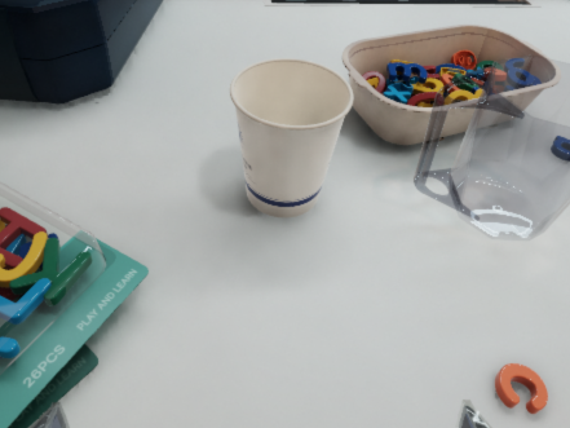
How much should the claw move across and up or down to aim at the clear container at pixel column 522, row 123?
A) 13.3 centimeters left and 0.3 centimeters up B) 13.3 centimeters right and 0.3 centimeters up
B) 13.3 centimeters right and 0.3 centimeters up
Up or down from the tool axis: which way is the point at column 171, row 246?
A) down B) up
A) down
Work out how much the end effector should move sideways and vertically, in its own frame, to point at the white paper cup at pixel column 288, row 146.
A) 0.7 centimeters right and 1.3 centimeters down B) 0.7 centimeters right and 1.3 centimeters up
A) 0.7 centimeters right and 1.3 centimeters down
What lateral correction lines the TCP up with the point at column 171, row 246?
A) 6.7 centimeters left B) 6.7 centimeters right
A) 6.7 centimeters left
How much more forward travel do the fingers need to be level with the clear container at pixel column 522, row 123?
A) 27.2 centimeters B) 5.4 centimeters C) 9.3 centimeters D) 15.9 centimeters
D) 15.9 centimeters
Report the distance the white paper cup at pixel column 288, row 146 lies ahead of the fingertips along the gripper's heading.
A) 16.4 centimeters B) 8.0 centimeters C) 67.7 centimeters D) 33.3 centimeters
A) 16.4 centimeters
